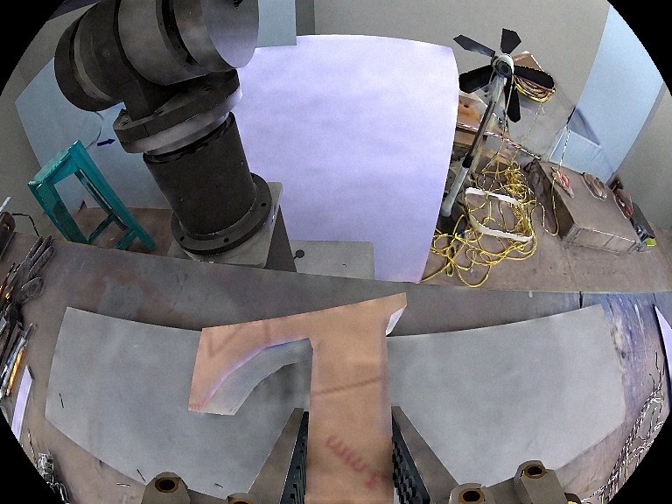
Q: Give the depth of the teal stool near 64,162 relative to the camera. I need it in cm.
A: 55.7
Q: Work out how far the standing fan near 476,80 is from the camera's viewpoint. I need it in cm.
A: 68.6
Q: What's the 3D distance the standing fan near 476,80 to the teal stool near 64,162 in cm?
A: 163.8
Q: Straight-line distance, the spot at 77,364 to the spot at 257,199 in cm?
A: 27.9
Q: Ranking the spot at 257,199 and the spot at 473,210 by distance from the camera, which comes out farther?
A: spot at 473,210
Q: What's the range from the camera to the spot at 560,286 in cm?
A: 100.0
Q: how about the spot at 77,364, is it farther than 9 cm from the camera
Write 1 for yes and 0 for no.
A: 1
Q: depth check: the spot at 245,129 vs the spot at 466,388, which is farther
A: spot at 245,129
